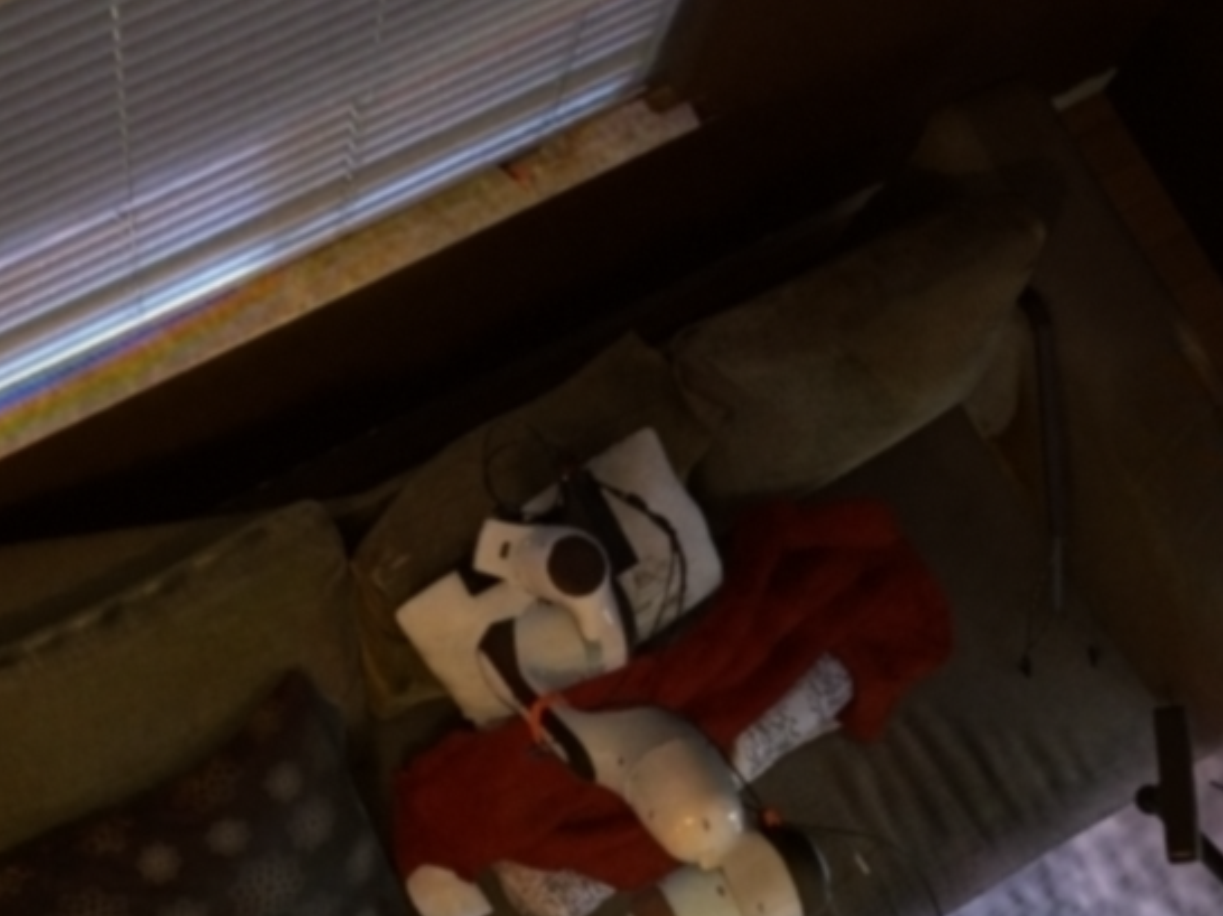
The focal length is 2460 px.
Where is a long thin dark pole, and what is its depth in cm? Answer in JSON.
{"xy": [1049, 453], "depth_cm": 354.6}
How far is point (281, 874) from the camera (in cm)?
316.8
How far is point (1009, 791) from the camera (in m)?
3.62
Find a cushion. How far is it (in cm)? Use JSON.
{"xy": [903, 346], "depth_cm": 336.7}
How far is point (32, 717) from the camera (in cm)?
299.0
